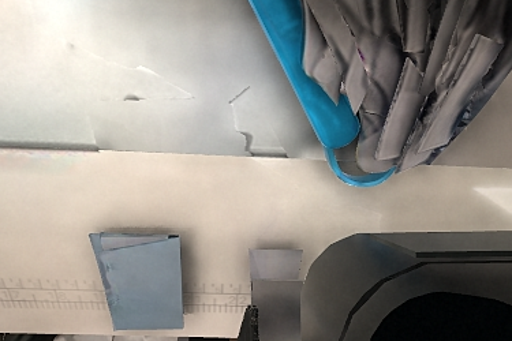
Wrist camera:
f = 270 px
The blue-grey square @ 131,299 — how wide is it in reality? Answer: 4.0 cm wide.
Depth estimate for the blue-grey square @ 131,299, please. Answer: Somewhere near 14.0 cm.
